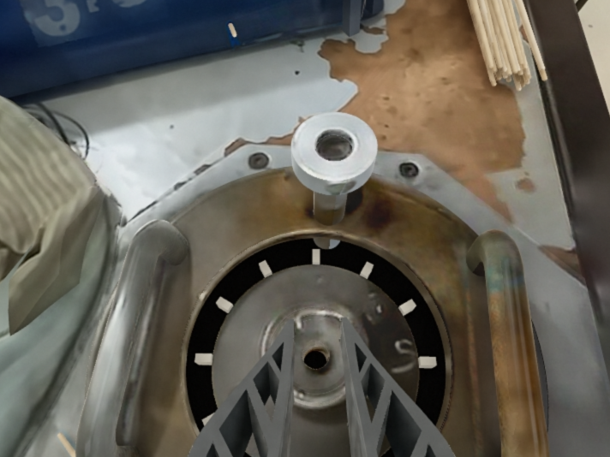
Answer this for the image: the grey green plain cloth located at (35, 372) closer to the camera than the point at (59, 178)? Yes
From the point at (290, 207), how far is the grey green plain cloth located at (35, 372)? 16.1 centimetres
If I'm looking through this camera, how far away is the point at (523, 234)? 27.1 centimetres
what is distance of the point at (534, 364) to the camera 16.4 centimetres
